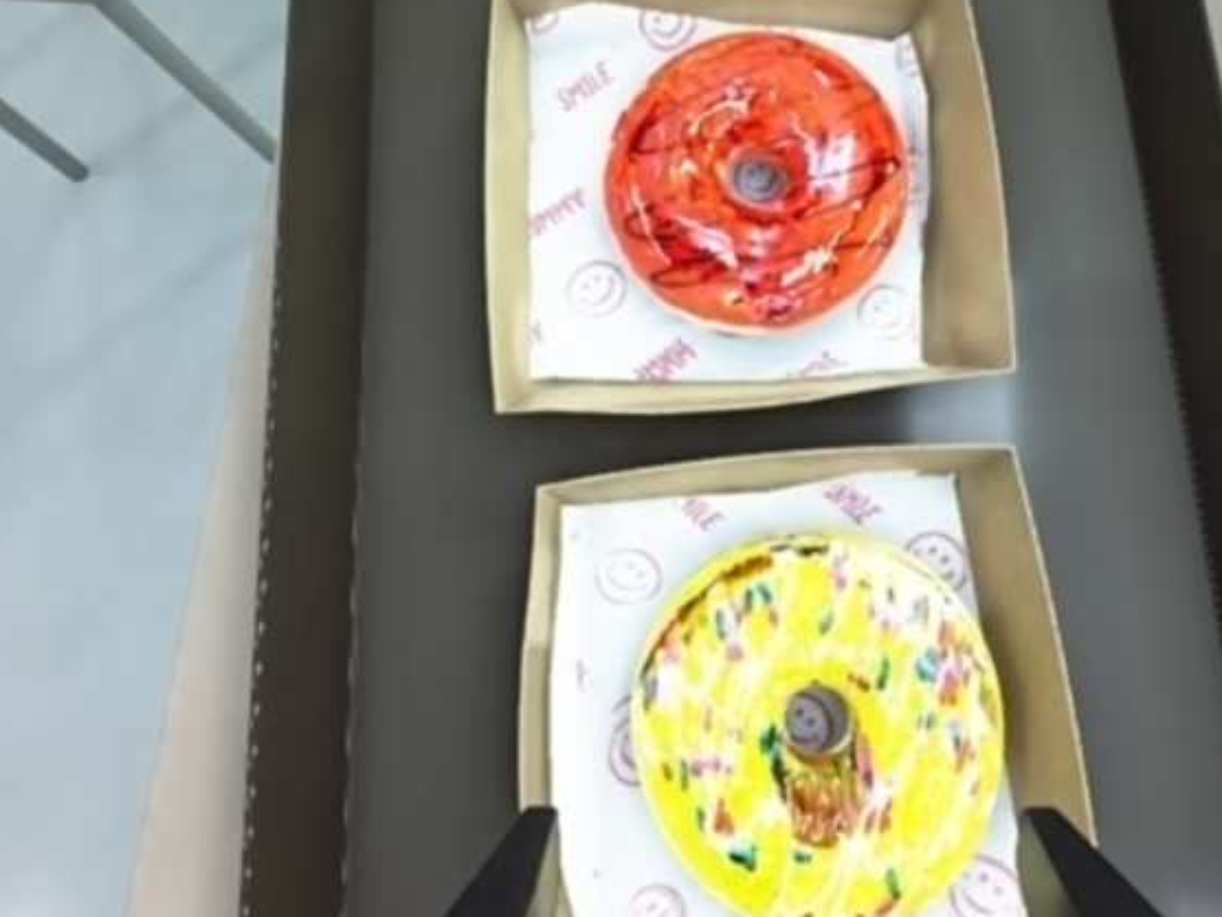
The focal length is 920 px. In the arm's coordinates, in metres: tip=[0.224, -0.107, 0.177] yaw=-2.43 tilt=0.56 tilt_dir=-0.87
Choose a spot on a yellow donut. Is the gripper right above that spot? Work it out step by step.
Yellow donut: pixel (913, 801)
Where the gripper would land: (750, 692)
Offset right in the image ≈ 0.040 m
Offset up in the image ≈ -0.025 m
Image right, in the arm's axes = (cos(yaw), sin(yaw)) = (cos(-2.43), sin(-2.43)) = (-0.757, -0.653)
Image up, in the arm's axes = (-sin(yaw), cos(yaw)) = (0.653, -0.757)
Move = offset right * image right + offset up * image up = 0.040 * (-0.757, -0.653) + (-0.025) * (0.653, -0.757) = (-0.047, -0.007) m
New position = tip + move = (0.224, -0.107) + (-0.047, -0.007) = (0.177, -0.114) m
Length of the move = sqrt((-0.047)^2 + (-0.007)^2) = 0.048 m
Lined up (within 0.02 m)? 0.048 >= 0.02, so no
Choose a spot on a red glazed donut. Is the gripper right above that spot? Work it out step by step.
Red glazed donut: pixel (717, 124)
Where the gripper would land: (750, 692)
Offset right in the image ≈ -0.007 m
Offset up in the image ≈ 0.157 m
Image right, in the arm's axes = (cos(yaw), sin(yaw)) = (cos(-2.43), sin(-2.43)) = (-0.757, -0.653)
Image up, in the arm's axes = (-sin(yaw), cos(yaw)) = (0.653, -0.757)
Move = offset right * image right + offset up * image up = -0.007 * (-0.757, -0.653) + 0.157 * (0.653, -0.757) = (0.108, -0.114) m
New position = tip + move = (0.224, -0.107) + (0.108, -0.114) = (0.332, -0.221) m
Length of the move = sqrt(0.108^2 + (-0.114)^2) = 0.157 m
Lined up (within 0.02 m)? 0.157 >= 0.02, so no
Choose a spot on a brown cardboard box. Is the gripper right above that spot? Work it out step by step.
Brown cardboard box: pixel (963, 126)
Where the gripper would land: (750, 692)
Offset right in the image ≈ 0.068 m
Offset up in the image ≈ 0.160 m
Image right, in the arm's axes = (cos(yaw), sin(yaw)) = (cos(-2.43), sin(-2.43)) = (-0.757, -0.653)
Image up, in the arm's axes = (-sin(yaw), cos(yaw)) = (0.653, -0.757)
Move = offset right * image right + offset up * image up = 0.068 * (-0.757, -0.653) + 0.160 * (0.653, -0.757) = (0.053, -0.166) m
New position = tip + move = (0.224, -0.107) + (0.053, -0.166) = (0.277, -0.273) m
Length of the move = sqrt(0.053^2 + (-0.166)^2) = 0.174 m
Lined up (within 0.02 m)? 0.174 >= 0.02, so no
